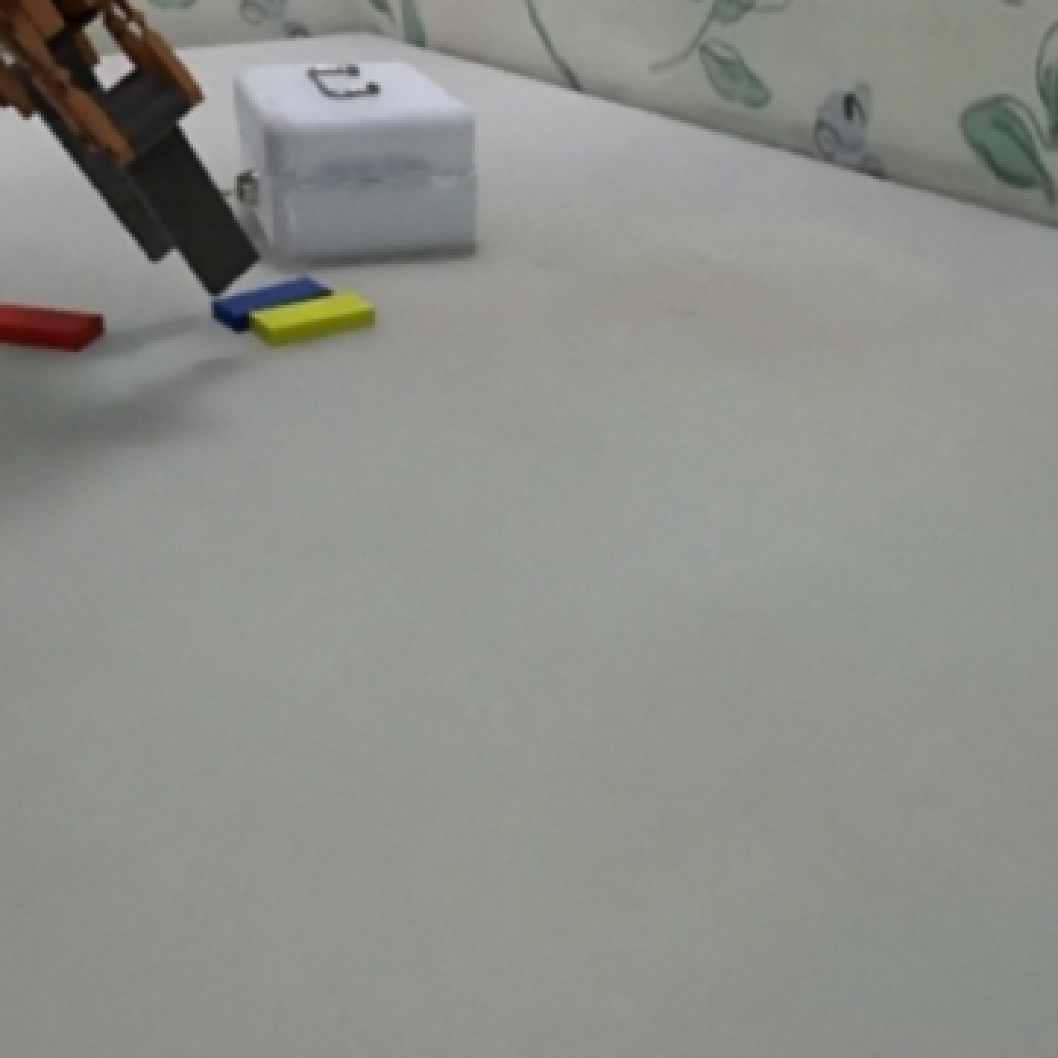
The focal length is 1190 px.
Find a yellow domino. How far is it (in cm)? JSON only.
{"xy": [271, 332], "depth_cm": 42.1}
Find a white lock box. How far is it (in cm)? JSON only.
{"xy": [320, 168], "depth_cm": 48.8}
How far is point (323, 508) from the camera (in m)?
0.326
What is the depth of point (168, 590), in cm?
29.1
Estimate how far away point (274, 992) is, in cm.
19.1
